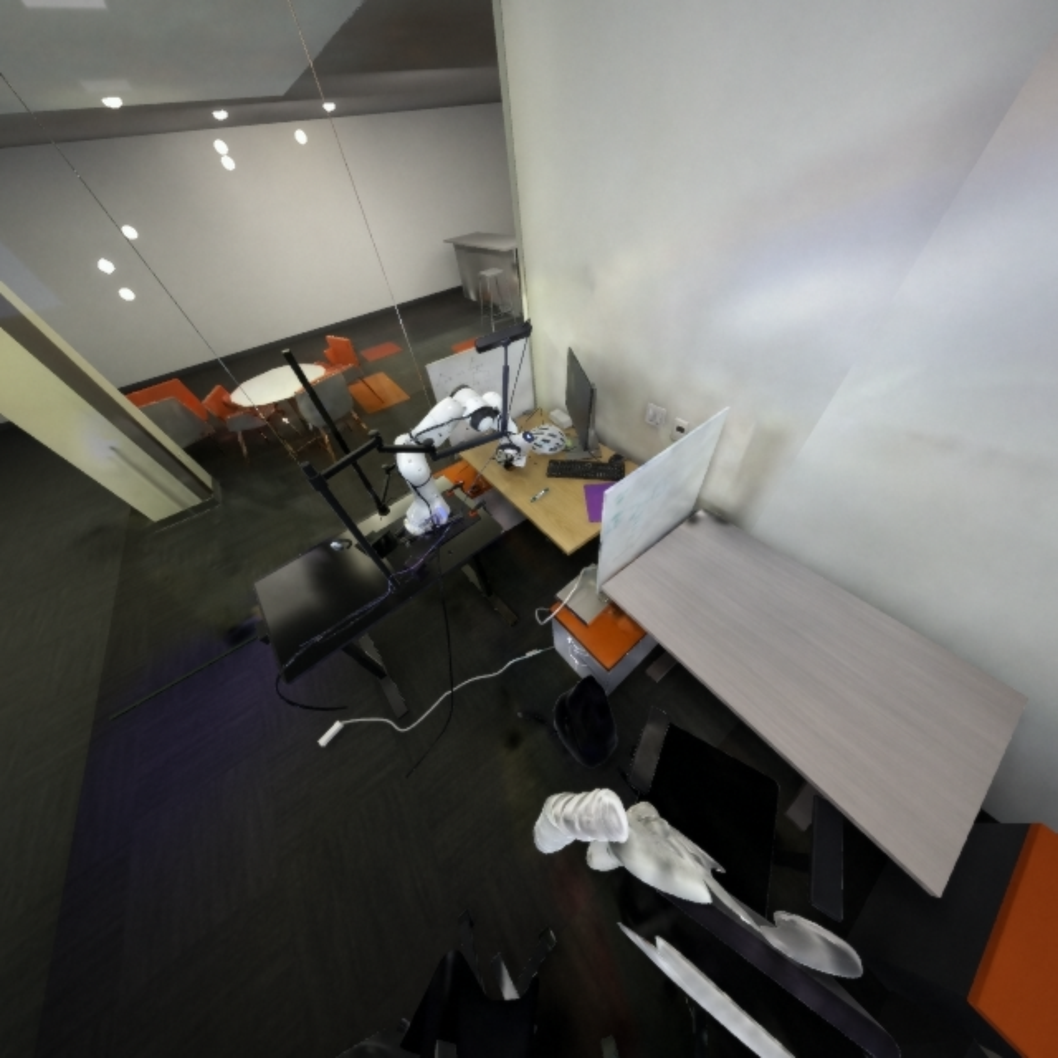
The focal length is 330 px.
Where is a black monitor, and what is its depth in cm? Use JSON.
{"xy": [581, 400], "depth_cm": 175.5}
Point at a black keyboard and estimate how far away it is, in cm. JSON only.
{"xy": [602, 473], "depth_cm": 189.9}
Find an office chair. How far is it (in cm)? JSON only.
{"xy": [465, 979], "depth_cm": 96.8}
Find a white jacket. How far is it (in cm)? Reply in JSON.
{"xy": [650, 842], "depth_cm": 73.2}
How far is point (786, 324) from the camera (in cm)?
112.2
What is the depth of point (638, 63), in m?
1.092
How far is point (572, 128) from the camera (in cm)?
136.3
